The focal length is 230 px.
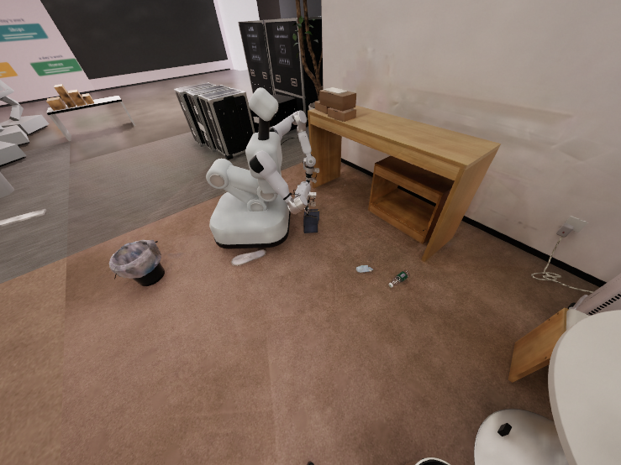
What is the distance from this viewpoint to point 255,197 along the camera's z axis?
175.0 centimetres

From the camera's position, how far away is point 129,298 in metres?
1.63

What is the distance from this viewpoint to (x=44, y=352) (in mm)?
1396

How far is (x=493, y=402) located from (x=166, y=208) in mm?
2906

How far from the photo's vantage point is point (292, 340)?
4.417 ft

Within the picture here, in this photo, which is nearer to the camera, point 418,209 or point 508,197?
point 508,197

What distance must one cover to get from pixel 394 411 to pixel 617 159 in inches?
68.20

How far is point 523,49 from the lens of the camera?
1.26 meters

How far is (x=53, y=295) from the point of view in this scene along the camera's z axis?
1695 mm

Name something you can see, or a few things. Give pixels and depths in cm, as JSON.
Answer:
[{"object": "trash bin", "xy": [139, 269], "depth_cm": 152.3}, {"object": "carton", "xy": [349, 102], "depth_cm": 171.8}, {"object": "denim trousers", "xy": [307, 220], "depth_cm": 204.9}]

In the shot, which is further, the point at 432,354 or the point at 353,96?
the point at 353,96

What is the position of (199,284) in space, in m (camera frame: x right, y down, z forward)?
(-0.804, 0.376, 1.681)

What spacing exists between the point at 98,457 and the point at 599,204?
2.88 m

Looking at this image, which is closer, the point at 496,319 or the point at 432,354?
the point at 432,354

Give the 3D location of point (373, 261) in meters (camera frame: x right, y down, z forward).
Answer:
(0.482, 0.220, 1.729)

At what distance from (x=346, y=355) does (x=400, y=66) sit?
7.080 ft

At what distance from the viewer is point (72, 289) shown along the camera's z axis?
1722 mm

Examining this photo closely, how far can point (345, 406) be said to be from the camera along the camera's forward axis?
43.44 inches
